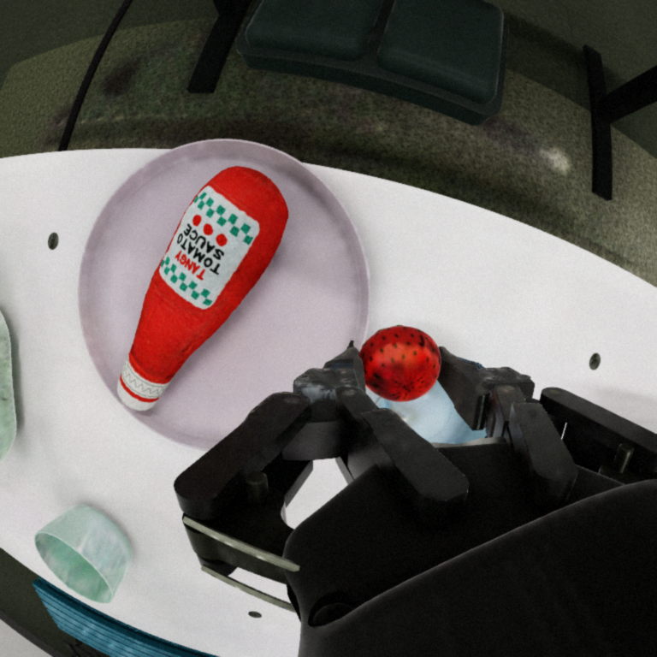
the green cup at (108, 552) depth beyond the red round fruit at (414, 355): 4.4 in
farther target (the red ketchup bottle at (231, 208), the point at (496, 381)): the red ketchup bottle at (231, 208)
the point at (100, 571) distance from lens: 9.5 in
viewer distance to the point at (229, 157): 9.9 in
